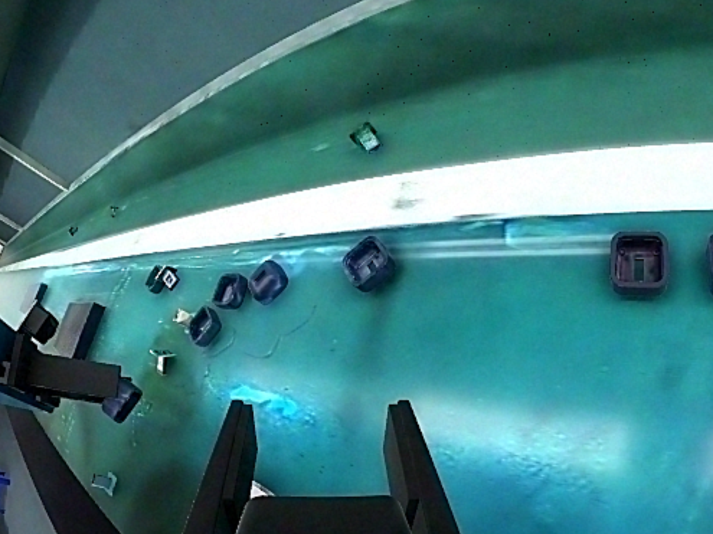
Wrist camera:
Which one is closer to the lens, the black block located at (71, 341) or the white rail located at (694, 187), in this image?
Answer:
the white rail
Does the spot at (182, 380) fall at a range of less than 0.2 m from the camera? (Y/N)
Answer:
N
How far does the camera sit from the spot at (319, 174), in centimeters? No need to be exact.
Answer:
about 39 cm
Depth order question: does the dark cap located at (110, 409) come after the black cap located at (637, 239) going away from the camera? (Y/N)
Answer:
Y
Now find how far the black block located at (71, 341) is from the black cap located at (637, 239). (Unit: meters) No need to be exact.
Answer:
about 0.70 m
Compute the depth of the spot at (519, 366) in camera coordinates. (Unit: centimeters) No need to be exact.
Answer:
about 20 cm
